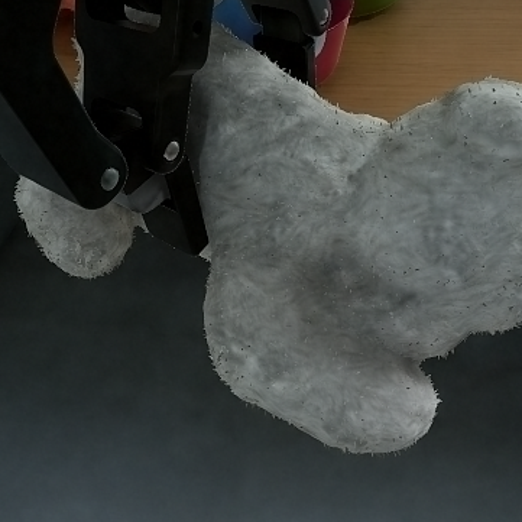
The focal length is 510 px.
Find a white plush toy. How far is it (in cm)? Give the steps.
Location: (324, 323)
Edge pixels: (338, 446), (402, 114)
Apparent span = √((402 − 338)² + (446 − 114)²) = 338 px
Physical span ≈ 8.4 cm
Distance = focal length × physical span / apparent span = 510 × 8.4 / 338 = 12.7 cm
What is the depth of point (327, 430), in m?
0.124
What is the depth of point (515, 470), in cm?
38.8
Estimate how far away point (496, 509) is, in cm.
37.2
